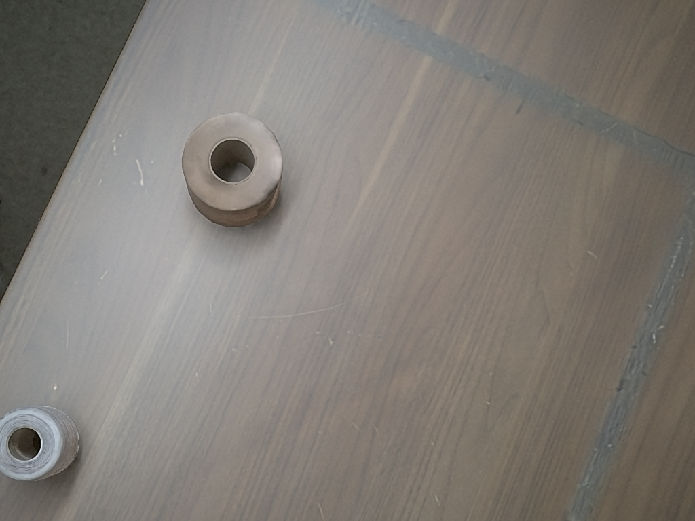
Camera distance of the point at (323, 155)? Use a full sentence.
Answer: From the lens, the point at (323, 155) is about 102.7 centimetres away.
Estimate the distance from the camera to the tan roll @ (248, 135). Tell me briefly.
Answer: The tan roll @ (248, 135) sits 93.8 centimetres from the camera.
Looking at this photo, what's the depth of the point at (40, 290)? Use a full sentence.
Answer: The estimated depth of the point at (40, 290) from the camera is 99.9 centimetres.
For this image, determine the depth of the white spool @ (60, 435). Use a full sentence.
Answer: The camera sees the white spool @ (60, 435) at a depth of 89.1 centimetres.
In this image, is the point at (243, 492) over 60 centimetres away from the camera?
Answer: yep
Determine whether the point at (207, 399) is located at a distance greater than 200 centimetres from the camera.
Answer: nope
